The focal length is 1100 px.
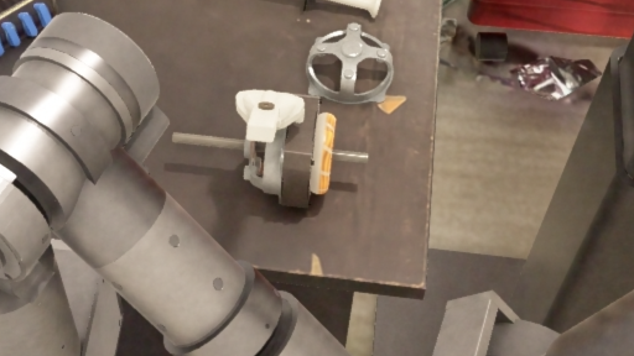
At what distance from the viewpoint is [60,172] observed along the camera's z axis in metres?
0.413

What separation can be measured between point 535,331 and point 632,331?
0.482ft

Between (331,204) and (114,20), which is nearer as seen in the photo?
(331,204)

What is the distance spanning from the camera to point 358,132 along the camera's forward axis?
0.905 m

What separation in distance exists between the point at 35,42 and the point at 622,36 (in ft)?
5.453

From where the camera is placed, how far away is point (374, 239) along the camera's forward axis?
2.793 ft

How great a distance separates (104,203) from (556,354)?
0.229m

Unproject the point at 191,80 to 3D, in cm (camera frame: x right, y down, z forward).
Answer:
(-10.7, -8.2, 92.7)

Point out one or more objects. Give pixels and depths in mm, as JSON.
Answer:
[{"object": "fan motor", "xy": [291, 148], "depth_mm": 809}, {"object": "cream knob pin", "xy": [368, 5], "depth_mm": 961}]

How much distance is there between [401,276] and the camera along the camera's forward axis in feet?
2.739

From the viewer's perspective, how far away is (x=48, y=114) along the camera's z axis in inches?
16.20

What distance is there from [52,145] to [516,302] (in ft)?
3.510

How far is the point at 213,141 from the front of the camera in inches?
33.39

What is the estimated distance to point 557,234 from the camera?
1.197 meters

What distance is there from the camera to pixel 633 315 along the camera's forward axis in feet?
1.589

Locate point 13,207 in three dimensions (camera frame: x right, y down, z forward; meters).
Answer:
(-0.112, 0.011, 0.398)

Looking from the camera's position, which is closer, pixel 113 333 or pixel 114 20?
pixel 113 333

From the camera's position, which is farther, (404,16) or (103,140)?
(404,16)
